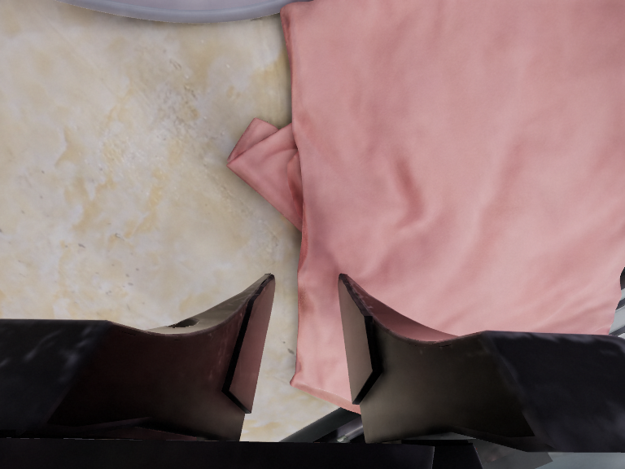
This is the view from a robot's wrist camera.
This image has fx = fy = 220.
Operator: What's the distance to the surface at (133, 10) from the camera position? In centimeters, please. Just the number.
Robot: 11.4
Operator: Depth comparison between the surface at (379, 38) and the surface at (527, 315): which is farther?
Robot: surface at (527, 315)
Operator: If I'm looking through this camera, how far away is the surface at (388, 267)? In centimeters, please. Just the number.
Robot: 14.8
Operator: Given 9 centimetres, is the surface at (249, 117) nearer the camera than that? Answer yes or no.
Robot: no
Operator: Say the depth of the surface at (210, 453). In centimeters, please. Just the number.
Robot: 2.0
Operator: Please tell me the depth of the surface at (49, 159) as seen from the camera. In centimeters, please. Just the number.
Robot: 14.8
Operator: Please give distance of the surface at (133, 10) from the surface at (527, 315). In centimeters, please. Just the number.
Robot: 30.3
Operator: If you measured straight from the surface at (388, 267) to the surface at (210, 453) with a ruler, what would you get? In centimeters, please. Just the number.
Robot: 14.1
